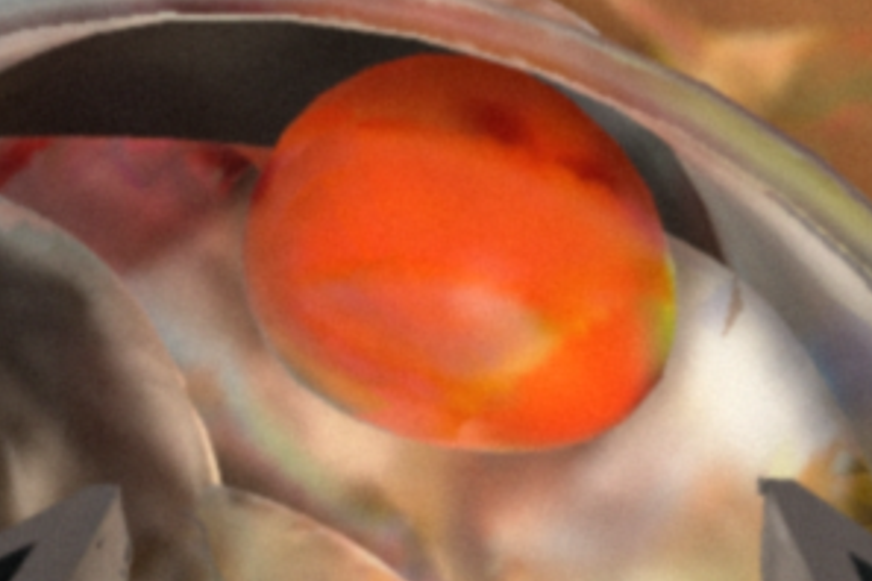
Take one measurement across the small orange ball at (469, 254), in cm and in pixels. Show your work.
Real size ≈ 3.1 cm
Opposite edges: (249, 199), (677, 306)
Size in the image = sqrt((677 - 249)^2 + (306 - 199)^2) = 441 px
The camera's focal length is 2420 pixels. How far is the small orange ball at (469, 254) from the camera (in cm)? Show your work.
Depth = focal length * real size / size in the image = 2420 * 3.1 / 441 = 17.0 cm
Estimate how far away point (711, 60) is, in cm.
23.7
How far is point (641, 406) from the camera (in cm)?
17.3
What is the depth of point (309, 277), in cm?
16.2
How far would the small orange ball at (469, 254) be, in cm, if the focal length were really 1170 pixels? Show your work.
Depth = focal length * real size / size in the image = 1170 * 3.1 / 441 = 8.2 cm
